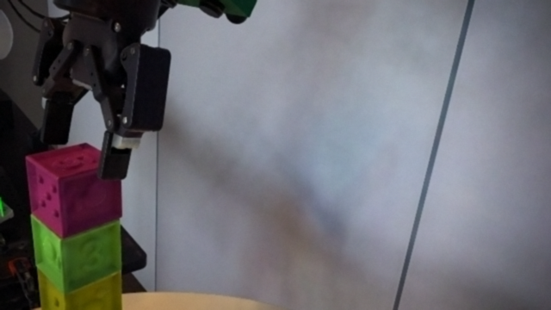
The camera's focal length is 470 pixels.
- What's the camera depth reading for the magenta cube at 57,176?
- 35.0 centimeters.
- which one is more distant the green cube at 86,259 or the spot at pixel 150,127
- The green cube at 86,259.
- Checking: how far is the spot at pixel 40,162 from my camera right now?
- 37.9 centimeters.
- Tell me whether the spot at pixel 82,73 is closer to the camera than the spot at pixel 15,126. (Y/N)
- Y.
- Looking at this photo, what's the depth of the spot at pixel 92,47?
- 34.1 centimeters.
- How far are the magenta cube at 57,176 and the green cube at 86,259 from each other?
- 8.7 centimeters.
- Tell me how far into the scene the spot at pixel 125,3 sits, measured from the camera.
- 32.9 centimeters.
